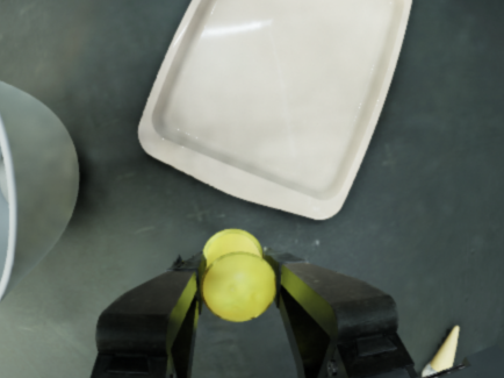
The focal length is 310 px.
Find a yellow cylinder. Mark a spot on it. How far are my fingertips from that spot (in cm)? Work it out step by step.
Where the fingertips would meet: pixel (234, 254), depth ~ 15.1 cm
Yellow cylinder: pixel (234, 282), depth ~ 12.0 cm
Forward = object depth - fingertip depth = 12.0 - 15.1 = -3.1 cm
Right of the fingertips ~ 0.0 cm
Down from the fingertips ~ 0.8 cm
Total distance = sqrt(forward**2 + right**2 + down**2) = sqrt((-3.1)**2 + 0.0**2 + 0.8**2) = 3.2 cm
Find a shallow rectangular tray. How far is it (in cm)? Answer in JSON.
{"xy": [330, 12], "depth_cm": 17.8}
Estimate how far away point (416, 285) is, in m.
0.24
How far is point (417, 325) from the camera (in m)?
0.25
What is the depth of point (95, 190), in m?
0.20
